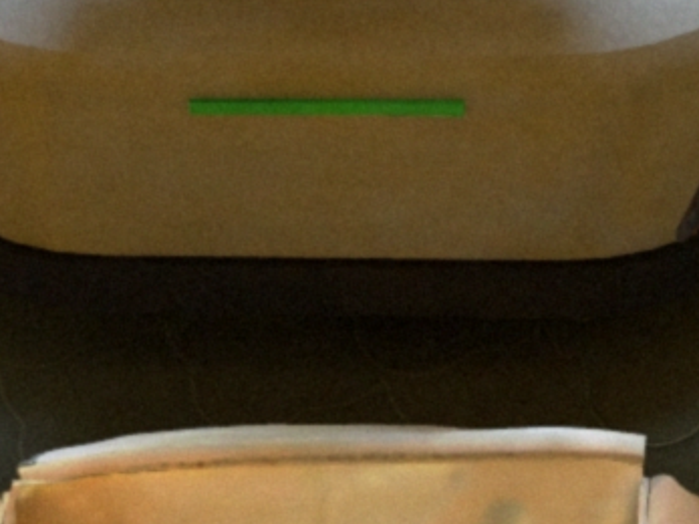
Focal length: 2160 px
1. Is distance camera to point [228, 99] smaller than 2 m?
yes
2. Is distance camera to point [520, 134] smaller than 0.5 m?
no
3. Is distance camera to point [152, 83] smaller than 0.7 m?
no
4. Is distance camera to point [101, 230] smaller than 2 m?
yes
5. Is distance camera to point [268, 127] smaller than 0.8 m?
no
